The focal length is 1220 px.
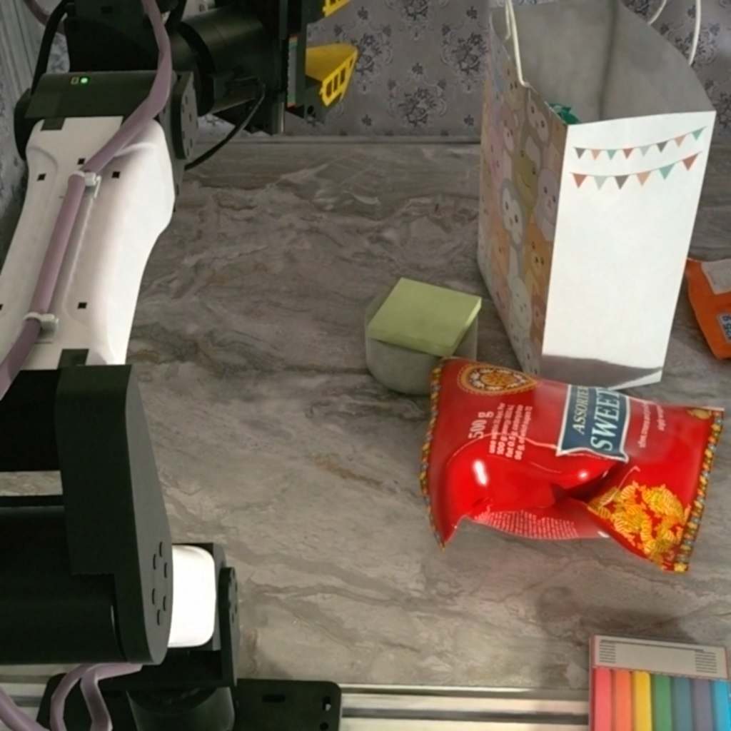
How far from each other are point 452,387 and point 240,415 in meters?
0.194

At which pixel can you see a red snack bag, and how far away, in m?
[497, 475], 0.893 m

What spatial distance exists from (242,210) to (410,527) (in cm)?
47.3

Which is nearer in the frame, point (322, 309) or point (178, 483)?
point (178, 483)

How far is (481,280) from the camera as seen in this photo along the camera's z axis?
1.183 metres

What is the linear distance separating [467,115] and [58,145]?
34.25 inches

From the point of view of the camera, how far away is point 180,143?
612 mm

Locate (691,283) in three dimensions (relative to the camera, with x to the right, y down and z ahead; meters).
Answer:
(0.304, -0.076, 1.136)

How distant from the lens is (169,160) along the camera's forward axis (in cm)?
59.5

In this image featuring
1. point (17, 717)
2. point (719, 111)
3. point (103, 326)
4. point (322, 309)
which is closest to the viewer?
point (17, 717)

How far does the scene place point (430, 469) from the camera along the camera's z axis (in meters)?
0.915

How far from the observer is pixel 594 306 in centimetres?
99.1

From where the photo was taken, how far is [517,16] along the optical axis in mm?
1035

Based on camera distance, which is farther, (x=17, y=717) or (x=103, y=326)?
(x=103, y=326)

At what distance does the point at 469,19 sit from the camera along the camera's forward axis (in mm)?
1298

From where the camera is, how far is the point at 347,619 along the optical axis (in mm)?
888

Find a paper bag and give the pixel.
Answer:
(611, 196)

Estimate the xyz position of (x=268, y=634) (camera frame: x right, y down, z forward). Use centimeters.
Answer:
(-7.0, 19.5, 88.0)

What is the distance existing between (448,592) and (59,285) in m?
0.498
